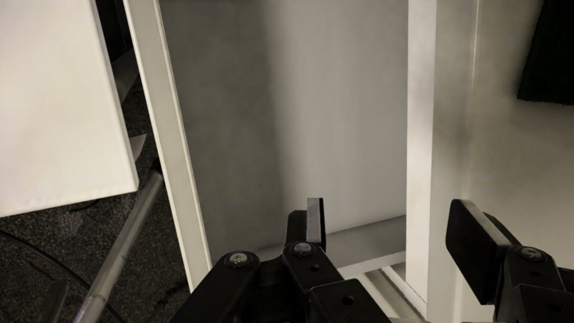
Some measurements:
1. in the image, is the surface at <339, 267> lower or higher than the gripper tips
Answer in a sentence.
In the image, the surface at <339, 267> appears lower than the gripper tips.
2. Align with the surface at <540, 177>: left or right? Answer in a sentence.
In this image, the surface at <540, 177> sits on the gripper's right.
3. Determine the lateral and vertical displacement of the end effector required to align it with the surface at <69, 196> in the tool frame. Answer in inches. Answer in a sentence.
Aligning the claw with the surface at <69, 196> in the tool frame takes 9.5 in to the left and 2.8 in down.
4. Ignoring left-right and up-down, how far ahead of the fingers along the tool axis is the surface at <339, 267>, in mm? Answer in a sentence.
For the fingertips to be even with the surface at <339, 267>, the arm must advance 196 mm.
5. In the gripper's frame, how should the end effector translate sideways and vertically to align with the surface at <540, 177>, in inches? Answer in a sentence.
Aligning the claw with the surface at <540, 177> in gripper coordinates takes 4.9 in to the right and 0.8 in down.
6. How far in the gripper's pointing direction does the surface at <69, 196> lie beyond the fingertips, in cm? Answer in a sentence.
The gripper's remaining advance to be level with the surface at <69, 196> is 16.6 cm.
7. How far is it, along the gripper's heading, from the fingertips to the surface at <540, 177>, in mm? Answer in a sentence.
Only counting the approach direction, the surface at <540, 177> is forward of the fingertip plane by 103 mm.
